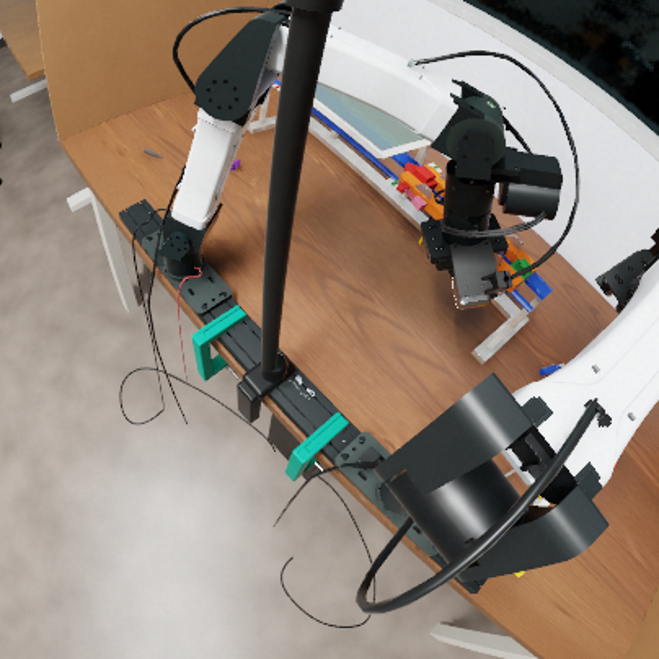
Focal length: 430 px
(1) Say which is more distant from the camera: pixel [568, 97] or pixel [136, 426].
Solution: pixel [136, 426]
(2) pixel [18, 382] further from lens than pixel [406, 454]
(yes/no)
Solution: yes
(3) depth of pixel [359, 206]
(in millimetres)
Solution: 899 millimeters
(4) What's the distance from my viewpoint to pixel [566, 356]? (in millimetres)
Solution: 805 millimeters
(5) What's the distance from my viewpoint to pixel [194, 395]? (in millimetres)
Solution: 1370 millimeters
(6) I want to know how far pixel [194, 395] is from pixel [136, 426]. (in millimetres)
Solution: 224 millimeters
